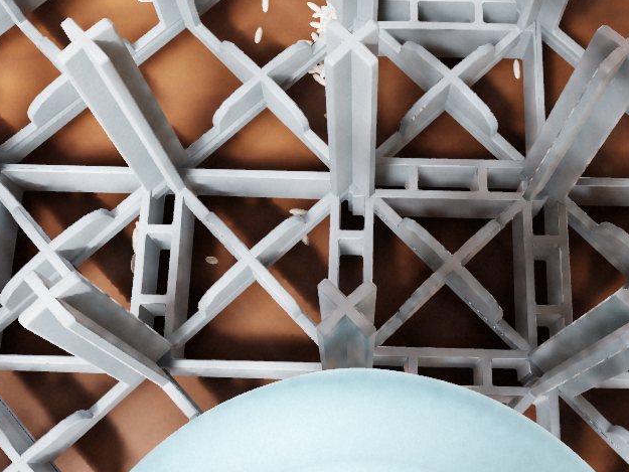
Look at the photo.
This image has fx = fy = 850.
The distance from the camera to the grey dishwasher rack at (113, 90) is 0.178 m.
Relative to the camera, point (102, 419) sits at a depth of 0.239 m.
Point (256, 334) has a depth from the camera of 0.244 m.
From where the picture was taken, point (586, 343) is about 0.178 m away.
Point (230, 121) appears at a camera distance of 0.242 m.
The z-distance from the camera to point (496, 48) is 0.245 m.
Point (135, 188) sits 0.252 m from the camera.
Point (181, 219) lies at roughly 0.236 m from the camera.
